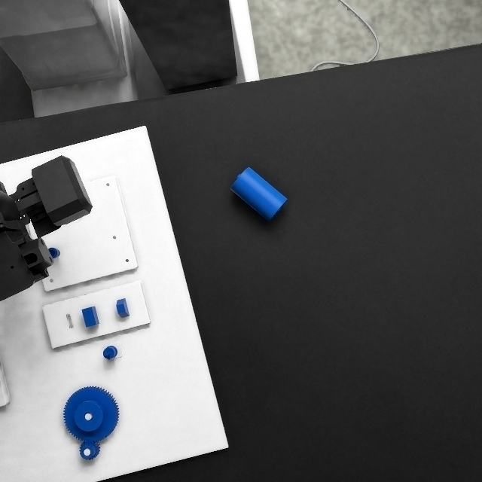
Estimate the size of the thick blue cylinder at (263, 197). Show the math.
Actual size ≈ 6.0 cm
Edges: (237, 176), (278, 210)
Size in pixels = √((278 - 237)² + (210 - 176)²) = 53 px
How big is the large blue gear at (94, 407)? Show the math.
Actual size ≈ 6.2 cm
Edges: (76, 436), (106, 390)
Size in pixels = √((106 - 76)² + (436 - 390)²) = 55 px
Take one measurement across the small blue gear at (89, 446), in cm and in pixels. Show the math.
Actual size ≈ 2.1 cm
Edges: (88, 459), (90, 440)
Size in pixels = √((90 - 88)² + (459 - 440)²) = 19 px
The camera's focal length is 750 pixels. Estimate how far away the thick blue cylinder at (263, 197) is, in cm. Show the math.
Distance = focal length × actual size / size in pixels = 750 × 6.0 / 53 = 84.9 cm
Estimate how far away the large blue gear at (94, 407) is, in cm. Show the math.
Distance = focal length × actual size / size in pixels = 750 × 6.2 / 55 = 84.5 cm
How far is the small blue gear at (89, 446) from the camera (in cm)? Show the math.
Distance = focal length × actual size / size in pixels = 750 × 2.1 / 19 = 82.9 cm
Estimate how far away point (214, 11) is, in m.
1.06
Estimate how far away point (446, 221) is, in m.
0.86
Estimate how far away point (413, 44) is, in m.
1.72
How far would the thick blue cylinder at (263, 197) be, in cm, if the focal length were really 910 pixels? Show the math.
Distance = focal length × actual size / size in pixels = 910 × 6.0 / 53 = 103.0 cm
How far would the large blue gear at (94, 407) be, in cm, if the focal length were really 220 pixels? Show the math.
Distance = focal length × actual size / size in pixels = 220 × 6.2 / 55 = 24.8 cm
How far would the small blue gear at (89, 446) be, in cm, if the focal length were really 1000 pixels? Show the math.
Distance = focal length × actual size / size in pixels = 1000 × 2.1 / 19 = 110.5 cm
